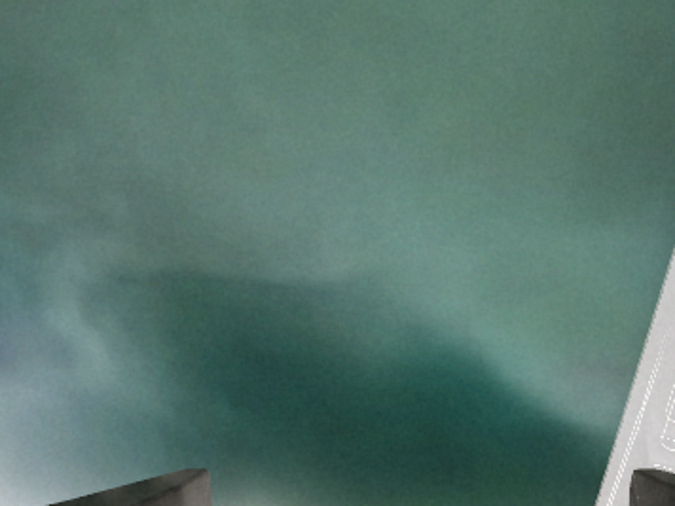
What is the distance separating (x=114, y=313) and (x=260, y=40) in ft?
0.26

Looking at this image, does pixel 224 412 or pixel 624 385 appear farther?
pixel 224 412

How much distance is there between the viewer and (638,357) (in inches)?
9.04

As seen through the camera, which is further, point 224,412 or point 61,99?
point 224,412

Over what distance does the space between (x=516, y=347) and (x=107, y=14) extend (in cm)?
9.9

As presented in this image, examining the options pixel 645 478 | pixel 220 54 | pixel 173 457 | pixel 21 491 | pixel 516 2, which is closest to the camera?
pixel 645 478

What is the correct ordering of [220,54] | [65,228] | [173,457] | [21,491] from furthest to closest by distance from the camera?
[21,491] → [173,457] → [65,228] → [220,54]

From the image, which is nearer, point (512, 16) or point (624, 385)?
point (512, 16)

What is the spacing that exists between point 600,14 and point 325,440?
116 mm

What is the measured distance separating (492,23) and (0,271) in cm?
12.8

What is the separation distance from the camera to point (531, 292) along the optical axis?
0.753ft

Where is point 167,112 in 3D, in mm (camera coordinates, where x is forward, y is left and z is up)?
(234, 32, 27)

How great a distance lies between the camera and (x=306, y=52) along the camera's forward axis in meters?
0.22

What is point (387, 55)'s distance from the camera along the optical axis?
21.3cm

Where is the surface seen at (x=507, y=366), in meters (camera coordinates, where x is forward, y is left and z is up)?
(0.241, -0.033, -0.022)

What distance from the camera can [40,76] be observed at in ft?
0.79

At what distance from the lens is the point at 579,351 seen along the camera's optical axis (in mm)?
233

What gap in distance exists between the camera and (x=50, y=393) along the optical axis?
0.29m

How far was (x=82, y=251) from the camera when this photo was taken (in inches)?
10.26

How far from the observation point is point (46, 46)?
9.25 inches

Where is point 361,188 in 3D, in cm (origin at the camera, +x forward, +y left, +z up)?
(22.9, -0.4, 1.2)

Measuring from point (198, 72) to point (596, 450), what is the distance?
0.11 meters

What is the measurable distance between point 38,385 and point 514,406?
11.3cm
